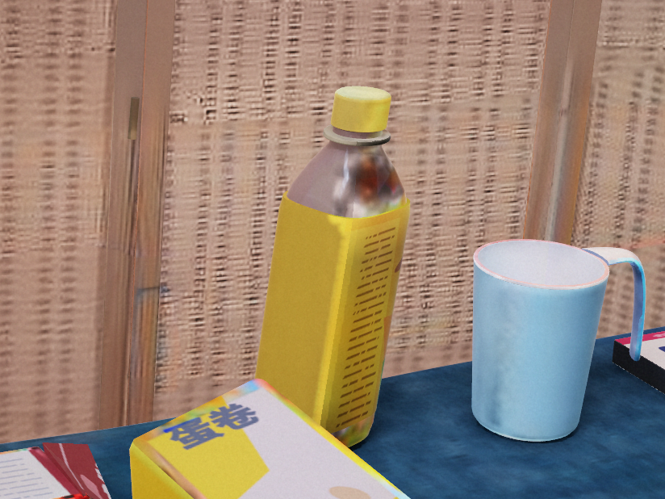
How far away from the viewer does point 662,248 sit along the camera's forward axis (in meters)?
1.695

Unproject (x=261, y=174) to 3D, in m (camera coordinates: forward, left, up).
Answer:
(1.500, 0.070, 0.074)

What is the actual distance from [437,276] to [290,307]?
0.819m

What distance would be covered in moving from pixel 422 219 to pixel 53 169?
0.397m

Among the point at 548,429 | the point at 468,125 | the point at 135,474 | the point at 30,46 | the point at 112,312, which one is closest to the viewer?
the point at 135,474

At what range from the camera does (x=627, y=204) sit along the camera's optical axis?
5.486 ft

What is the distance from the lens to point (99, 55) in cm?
140.0

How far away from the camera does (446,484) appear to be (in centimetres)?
83.2

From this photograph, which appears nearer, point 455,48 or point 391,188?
point 391,188

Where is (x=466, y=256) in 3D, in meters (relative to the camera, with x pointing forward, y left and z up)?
(1.640, -0.143, -0.007)

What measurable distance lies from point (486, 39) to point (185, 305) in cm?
40.7

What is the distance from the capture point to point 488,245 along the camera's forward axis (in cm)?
90.3

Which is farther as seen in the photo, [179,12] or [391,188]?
[179,12]

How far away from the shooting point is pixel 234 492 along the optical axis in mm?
660

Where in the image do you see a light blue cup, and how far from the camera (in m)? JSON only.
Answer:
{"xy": [534, 318], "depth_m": 0.853}

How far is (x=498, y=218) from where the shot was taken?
164.1 centimetres

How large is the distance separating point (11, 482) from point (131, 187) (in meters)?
0.723

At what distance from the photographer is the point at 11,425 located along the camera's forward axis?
150.1cm

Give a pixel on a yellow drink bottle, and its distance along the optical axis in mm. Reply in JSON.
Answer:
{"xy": [355, 219], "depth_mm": 794}
